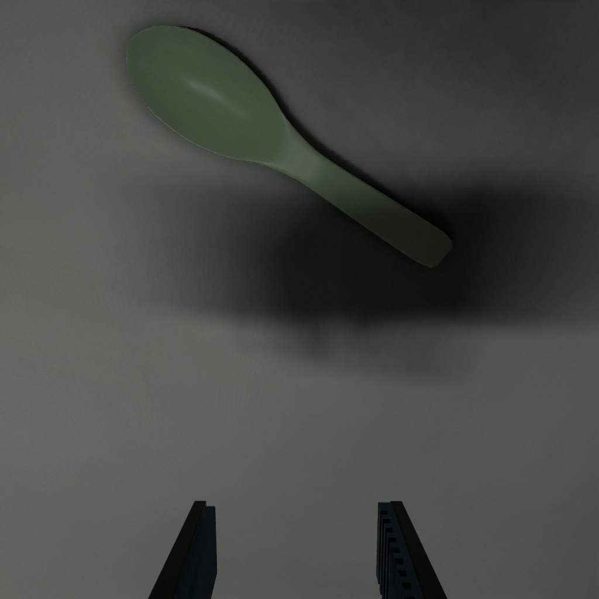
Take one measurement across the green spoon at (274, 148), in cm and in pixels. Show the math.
True size ≈ 14.1 cm
Edge pixels: (133, 36), (413, 259)
Apparent size = √((413 − 133)² + (259 − 36)²) = 358 px
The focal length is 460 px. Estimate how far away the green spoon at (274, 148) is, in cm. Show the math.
Distance = focal length × true size / apparent size = 460 × 14.1 / 358 = 18.1 cm
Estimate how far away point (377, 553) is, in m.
0.139
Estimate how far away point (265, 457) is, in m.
0.291
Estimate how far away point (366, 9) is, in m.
0.168
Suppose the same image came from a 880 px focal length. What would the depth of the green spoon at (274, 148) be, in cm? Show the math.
Distance = focal length × true size / apparent size = 880 × 14.1 / 358 = 34.7 cm
